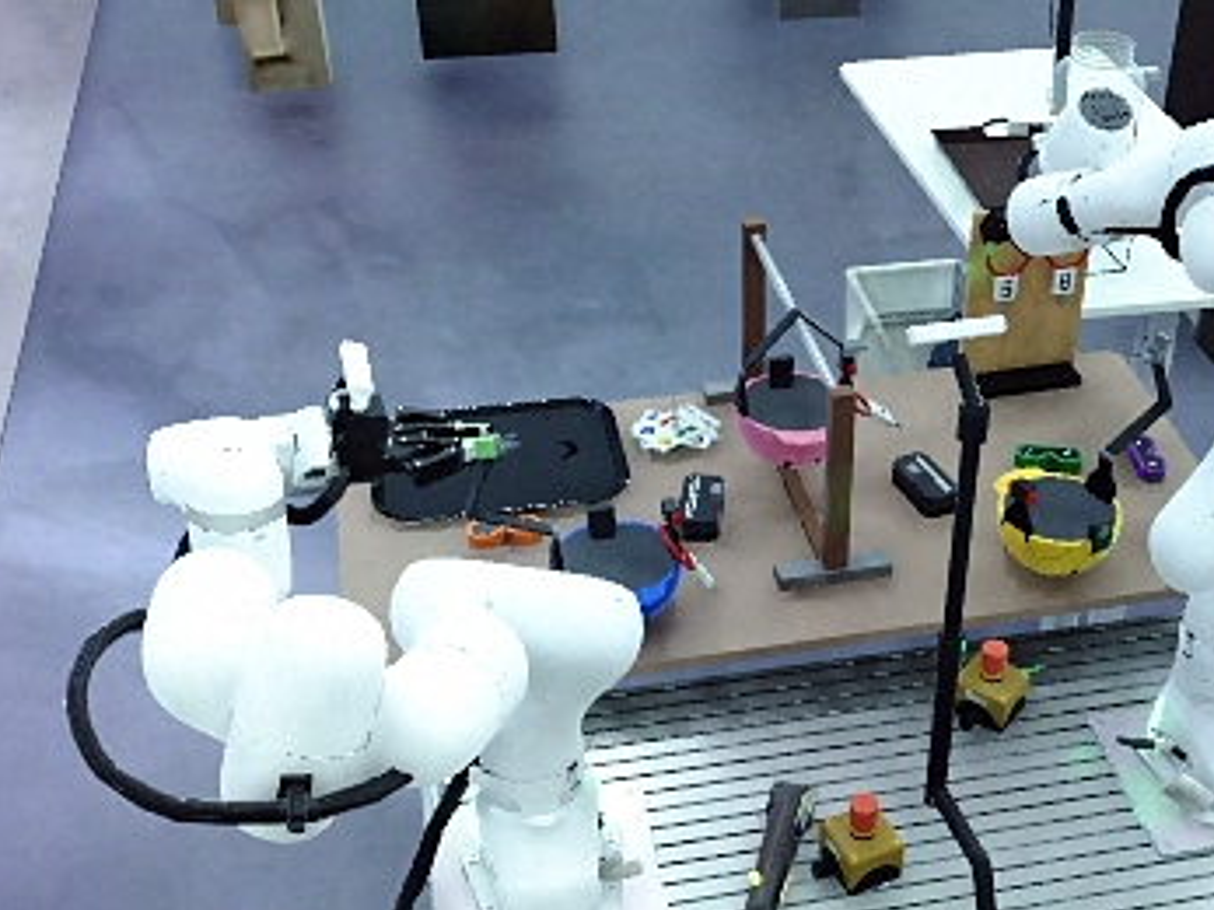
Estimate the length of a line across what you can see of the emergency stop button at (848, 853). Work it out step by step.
True size ≈ 10.6 cm
Edges: (812, 876), (891, 827)
Size in the image = √((891 − 812)² + (876 − 827)²) = 93 px
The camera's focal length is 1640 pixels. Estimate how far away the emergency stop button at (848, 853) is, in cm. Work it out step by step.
Distance from the camera = focal length × true size / size in the image = 1640 × 10.6 / 93 = 186.9 cm
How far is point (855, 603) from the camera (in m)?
2.079
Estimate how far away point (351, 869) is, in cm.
287.1
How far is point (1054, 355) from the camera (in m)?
2.521
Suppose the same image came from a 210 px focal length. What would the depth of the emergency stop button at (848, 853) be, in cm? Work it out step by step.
Distance from the camera = focal length × true size / size in the image = 210 × 10.6 / 93 = 23.9 cm
